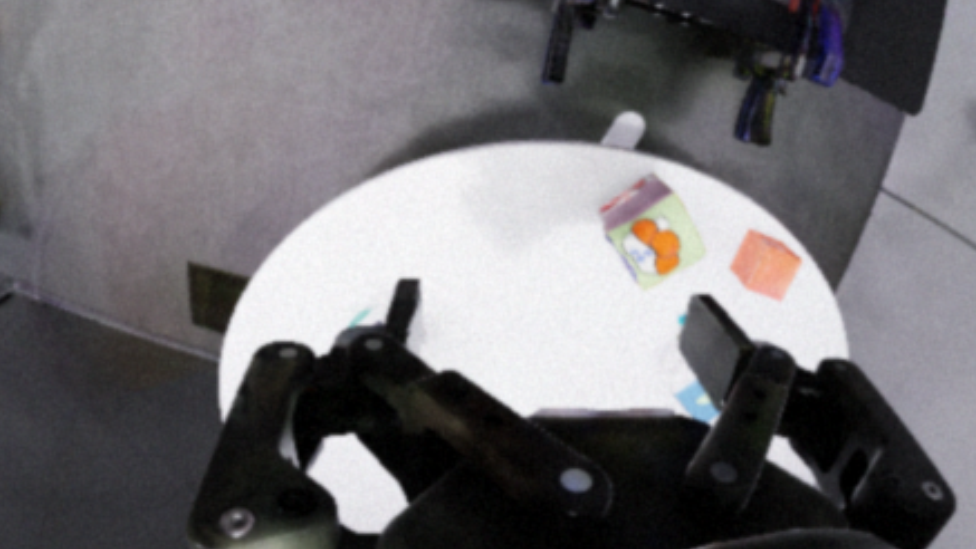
Say whether the arm needs to shift left or right to align with the small red-orange cube toy @ <753, 264>.
A. left
B. right
-> B
What's the sideways correction so the jaws line up with the spot at pixel <445, 204>?
A. 5.5 centimeters right
B. 5.5 centimeters left
-> B
fingertips to the spot at pixel <331, 213> under 90 centimeters?
A. No
B. Yes
-> B
How much more must the gripper move forward for its fingers to be level with the small red-orange cube toy @ <753, 264>?
A. 117.3 centimeters
B. 60.5 centimeters
C. 16.1 centimeters
D. 31.2 centimeters
-> D
Along the viewing direction, how far away is the spot at pixel <445, 204>?
A. 30.8 centimeters
B. 17.3 centimeters
C. 54.8 centimeters
-> C
